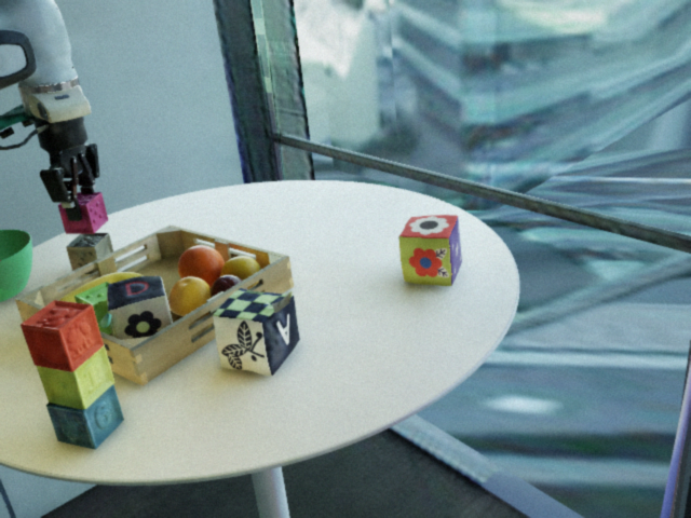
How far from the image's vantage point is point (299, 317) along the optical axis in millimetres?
1039

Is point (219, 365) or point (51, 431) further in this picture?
point (219, 365)

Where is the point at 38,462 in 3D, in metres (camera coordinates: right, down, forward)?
(-0.346, 0.229, 0.806)

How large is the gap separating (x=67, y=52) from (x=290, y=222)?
485 millimetres

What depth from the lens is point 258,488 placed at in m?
1.341

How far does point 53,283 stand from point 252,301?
1.204 feet

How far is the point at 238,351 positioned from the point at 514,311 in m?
0.387

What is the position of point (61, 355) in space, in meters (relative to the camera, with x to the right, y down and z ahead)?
(-0.304, 0.103, 0.764)

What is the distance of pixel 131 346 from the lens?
90.5 centimetres

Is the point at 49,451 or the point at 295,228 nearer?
the point at 49,451

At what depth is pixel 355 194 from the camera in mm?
1460

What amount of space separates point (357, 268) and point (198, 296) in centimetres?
26.9

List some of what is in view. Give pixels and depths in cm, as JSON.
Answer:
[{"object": "purple cube", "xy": [95, 204], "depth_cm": 121.9}, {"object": "orange red cube", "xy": [51, 345], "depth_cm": 76.3}, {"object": "patterned cube", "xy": [255, 346], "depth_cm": 89.7}, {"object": "yellow cube", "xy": [77, 396], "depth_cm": 79.5}, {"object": "blue cube", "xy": [87, 427], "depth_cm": 80.1}]

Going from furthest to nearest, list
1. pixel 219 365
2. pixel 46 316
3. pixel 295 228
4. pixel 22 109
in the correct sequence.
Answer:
pixel 295 228 > pixel 22 109 > pixel 219 365 > pixel 46 316

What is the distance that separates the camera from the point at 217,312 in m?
0.913

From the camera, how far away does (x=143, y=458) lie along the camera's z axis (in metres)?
0.796

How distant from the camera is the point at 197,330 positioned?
0.977 metres

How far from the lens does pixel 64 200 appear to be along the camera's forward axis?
1146mm
